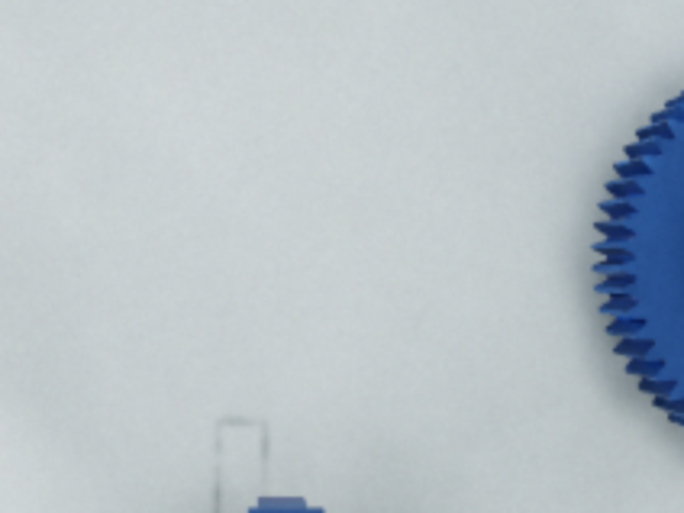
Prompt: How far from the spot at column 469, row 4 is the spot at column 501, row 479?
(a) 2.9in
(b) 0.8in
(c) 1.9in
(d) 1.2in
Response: a

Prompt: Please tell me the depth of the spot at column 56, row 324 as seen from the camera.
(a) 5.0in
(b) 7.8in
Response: a

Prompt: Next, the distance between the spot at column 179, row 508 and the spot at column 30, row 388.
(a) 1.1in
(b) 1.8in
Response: a

